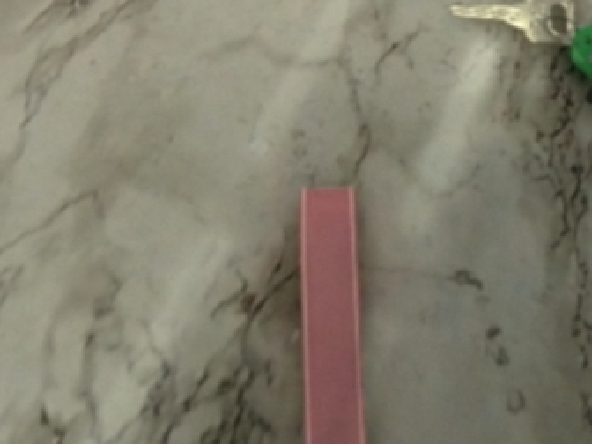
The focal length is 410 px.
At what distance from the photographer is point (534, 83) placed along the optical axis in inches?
5.60

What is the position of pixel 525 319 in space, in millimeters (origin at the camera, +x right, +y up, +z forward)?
(76, -27, 137)

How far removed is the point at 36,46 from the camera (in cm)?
16.4

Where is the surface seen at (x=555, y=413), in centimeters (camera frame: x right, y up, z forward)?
(8.0, -5.2, 13.4)

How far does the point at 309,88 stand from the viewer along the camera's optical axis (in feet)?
0.495

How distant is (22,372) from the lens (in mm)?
152

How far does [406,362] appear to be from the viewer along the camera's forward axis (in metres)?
0.140

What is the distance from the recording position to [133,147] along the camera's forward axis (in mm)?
156

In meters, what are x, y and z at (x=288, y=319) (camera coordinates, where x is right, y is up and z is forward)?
(0.000, -0.025, 0.145)

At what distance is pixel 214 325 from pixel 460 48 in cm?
13.4

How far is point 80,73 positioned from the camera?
6.33 inches

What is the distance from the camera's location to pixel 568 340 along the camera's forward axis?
13.5cm

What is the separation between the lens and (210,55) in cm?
15.6
